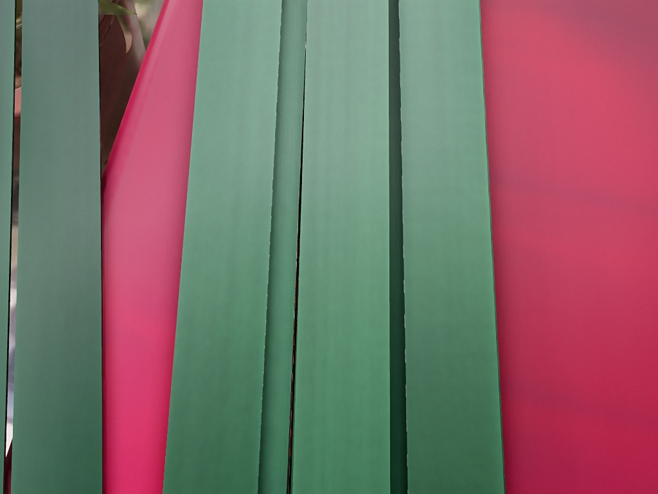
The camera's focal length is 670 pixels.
Q: Are the camera and the spot at (x=297, y=425) separated by more than 6 cm?
A: yes
Q: Compute the depth of the green strip at pixel (x=331, y=271) in camera coordinates.
A: 11.6 cm
Q: In three-dimensional space, how far apart are the green strip at pixel (x=331, y=271) and the spot at (x=163, y=320)?
A: 3.6 cm
